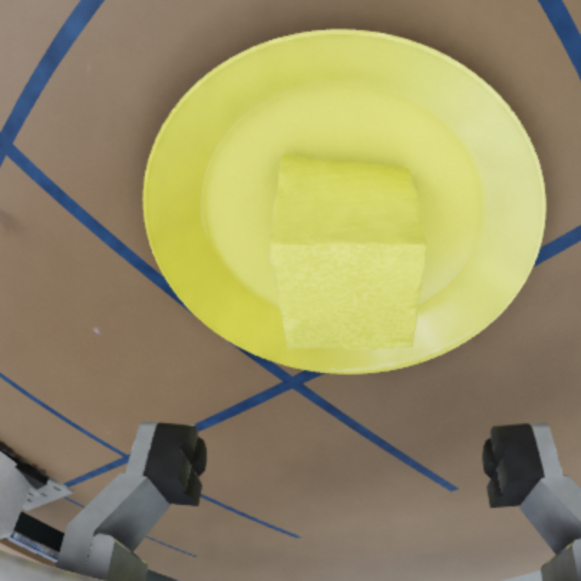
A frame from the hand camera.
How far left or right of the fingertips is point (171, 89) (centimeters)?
left by 7.7
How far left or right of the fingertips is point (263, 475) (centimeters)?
left by 8.4
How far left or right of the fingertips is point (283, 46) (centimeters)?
left by 2.3
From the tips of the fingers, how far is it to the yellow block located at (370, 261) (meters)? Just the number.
0.064
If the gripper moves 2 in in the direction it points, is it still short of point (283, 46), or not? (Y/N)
Y
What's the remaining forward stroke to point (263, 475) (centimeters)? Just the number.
12.5
